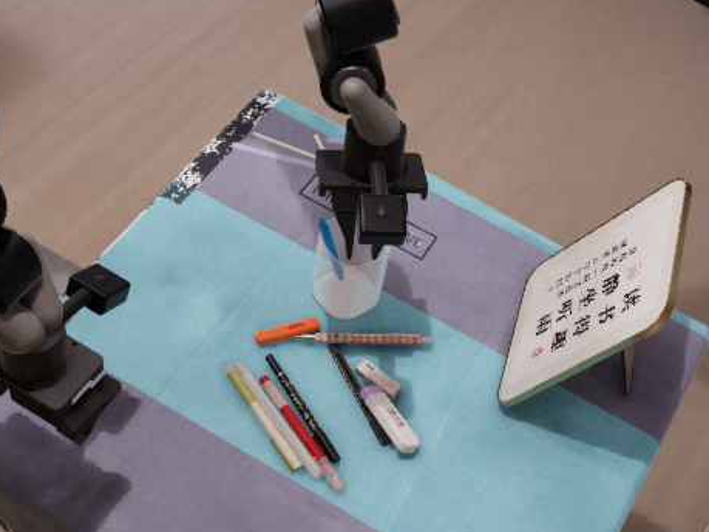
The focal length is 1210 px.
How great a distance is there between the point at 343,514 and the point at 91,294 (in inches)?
12.92

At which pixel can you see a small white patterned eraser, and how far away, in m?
[390,385], 1.266 m

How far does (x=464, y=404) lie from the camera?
1.275 meters

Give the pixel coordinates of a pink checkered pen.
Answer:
(407,337)

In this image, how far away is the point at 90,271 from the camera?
109.2cm

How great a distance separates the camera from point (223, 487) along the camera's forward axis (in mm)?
1182

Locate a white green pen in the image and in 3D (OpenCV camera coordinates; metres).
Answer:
[275, 436], at (-0.079, 0.171, 1.212)

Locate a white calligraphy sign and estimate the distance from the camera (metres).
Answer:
(601, 303), 1.205 metres

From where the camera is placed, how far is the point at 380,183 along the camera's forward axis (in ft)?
3.565

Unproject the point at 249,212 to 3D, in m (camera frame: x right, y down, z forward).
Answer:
(-0.121, -0.062, 1.400)

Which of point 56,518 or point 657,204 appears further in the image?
point 657,204

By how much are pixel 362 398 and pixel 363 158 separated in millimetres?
274

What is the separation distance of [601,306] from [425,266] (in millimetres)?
248

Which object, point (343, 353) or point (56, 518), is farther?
point (343, 353)

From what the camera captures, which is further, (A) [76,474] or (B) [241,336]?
(B) [241,336]

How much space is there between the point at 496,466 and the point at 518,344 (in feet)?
0.474

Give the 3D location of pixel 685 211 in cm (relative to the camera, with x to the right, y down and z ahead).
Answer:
(32.1, -5.3, 117.7)

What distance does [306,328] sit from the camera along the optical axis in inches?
51.02

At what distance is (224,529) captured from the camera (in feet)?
3.792

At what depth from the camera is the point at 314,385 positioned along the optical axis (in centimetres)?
126.7

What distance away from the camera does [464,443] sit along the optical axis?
124.6 cm
